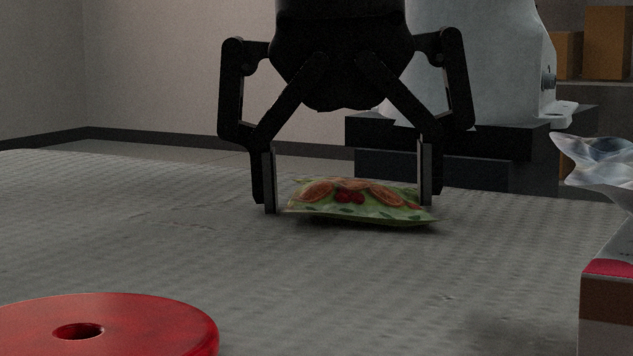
- which farther point [136, 332] vs the green snack bag near [396, 209]: The green snack bag near [396, 209]
- nearest to cam (point [26, 261]|point [395, 316]): Point [395, 316]
- camera distance point [444, 147] minus point [392, 2]: 0.273 metres
- estimated depth of point [478, 0]: 0.775 metres
